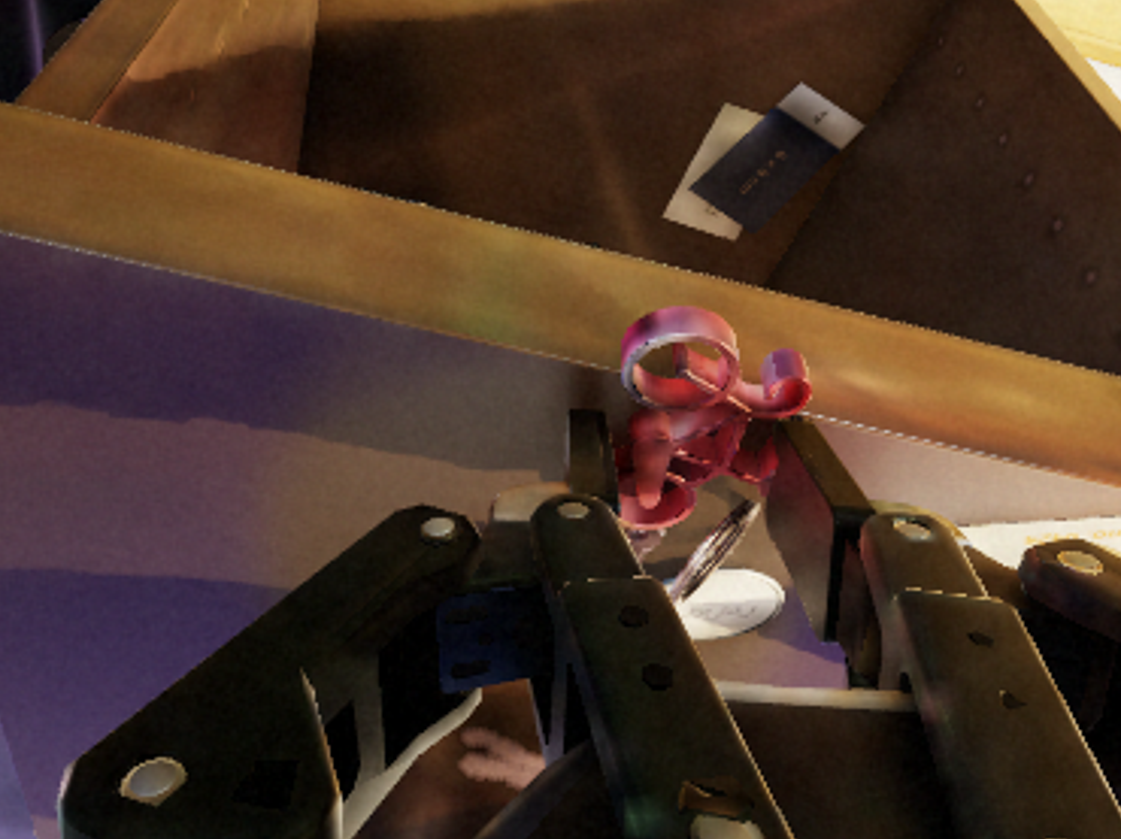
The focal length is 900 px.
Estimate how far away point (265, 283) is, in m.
0.150
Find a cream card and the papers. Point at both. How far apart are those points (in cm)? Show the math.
Cream card: pixel (737, 119), depth ~ 54.8 cm
Papers: pixel (743, 186), depth ~ 57.8 cm
Offset in the image plane ~ 3.9 cm
Depth offset = 57.8 - 54.8 = 3.0 cm
Straight-line distance = sqrt(offset in the image plane**2 + depth offset**2) = sqrt(3.9**2 + 3.0**2) = 4.9 cm
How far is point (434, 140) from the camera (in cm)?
57.4
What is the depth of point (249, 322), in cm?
15.4
